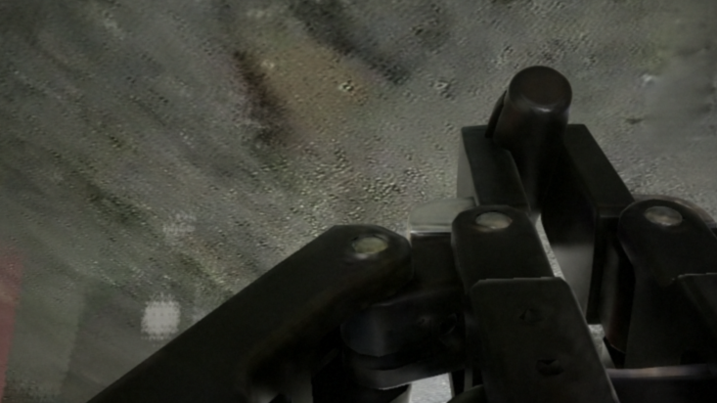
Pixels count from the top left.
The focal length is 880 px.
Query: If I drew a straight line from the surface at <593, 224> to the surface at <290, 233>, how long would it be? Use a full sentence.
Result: In the real scene, the surface at <593, 224> and the surface at <290, 233> are separated by 0.253 m, point to point.
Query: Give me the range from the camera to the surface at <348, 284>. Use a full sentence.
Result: Along the camera's viewing axis, the surface at <348, 284> is 0.113 m out.
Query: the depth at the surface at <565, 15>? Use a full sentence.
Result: The depth of the surface at <565, 15> is 0.266 m.
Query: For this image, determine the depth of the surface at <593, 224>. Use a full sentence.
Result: The estimated depth of the surface at <593, 224> from the camera is 0.137 m.
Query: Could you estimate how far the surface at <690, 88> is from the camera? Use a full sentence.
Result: The depth of the surface at <690, 88> is 0.300 m.
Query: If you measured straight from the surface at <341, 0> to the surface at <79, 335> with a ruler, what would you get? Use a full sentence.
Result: The distance separating the surface at <341, 0> and the surface at <79, 335> is roughly 0.292 m.
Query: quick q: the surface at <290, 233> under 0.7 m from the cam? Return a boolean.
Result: true
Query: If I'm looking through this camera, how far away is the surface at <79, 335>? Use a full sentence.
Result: Measured from the camera, the surface at <79, 335> is 0.474 m away.
